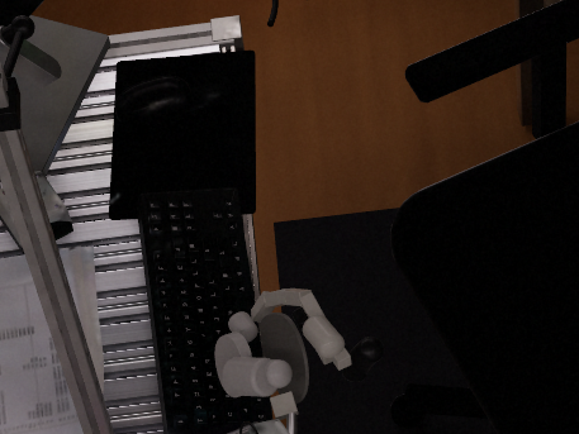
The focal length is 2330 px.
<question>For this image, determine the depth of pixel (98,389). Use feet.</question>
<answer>8.7 ft</answer>
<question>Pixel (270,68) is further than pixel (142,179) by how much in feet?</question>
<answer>3.4 ft</answer>
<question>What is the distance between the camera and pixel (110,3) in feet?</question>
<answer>13.6 ft</answer>
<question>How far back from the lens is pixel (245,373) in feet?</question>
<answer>8.0 ft</answer>
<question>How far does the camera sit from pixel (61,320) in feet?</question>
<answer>8.2 ft</answer>
